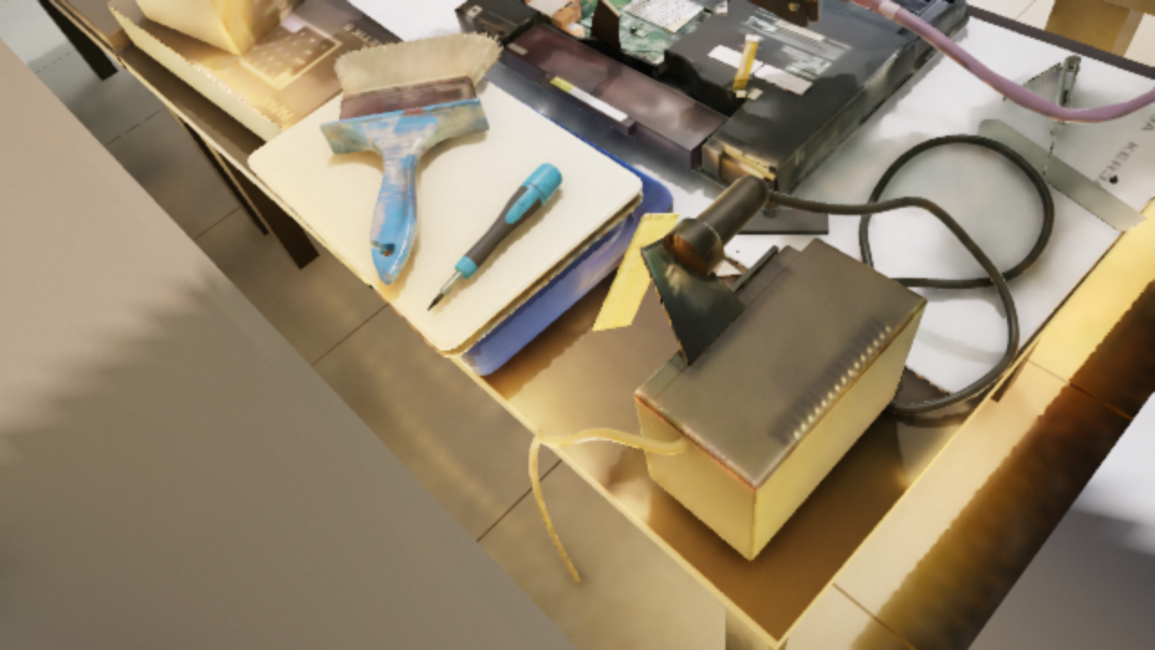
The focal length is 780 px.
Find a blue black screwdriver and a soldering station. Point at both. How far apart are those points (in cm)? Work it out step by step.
Blue black screwdriver: at (553, 181), depth ≈ 47.2 cm
Soldering station: at (764, 369), depth ≈ 34.5 cm
Gap in the image plane ≈ 14.4 cm
Depth gap = 47.2 - 34.5 = 12.7 cm
Distance = √(gap in the image plane² + depth gap²) = √(14.4² + 12.7²) = 19.2 cm
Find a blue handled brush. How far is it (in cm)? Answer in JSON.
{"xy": [417, 91], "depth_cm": 53.0}
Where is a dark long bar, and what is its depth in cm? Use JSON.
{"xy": [582, 65], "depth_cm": 59.2}
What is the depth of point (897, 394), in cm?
43.8
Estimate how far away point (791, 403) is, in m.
0.334
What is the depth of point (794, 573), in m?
0.392
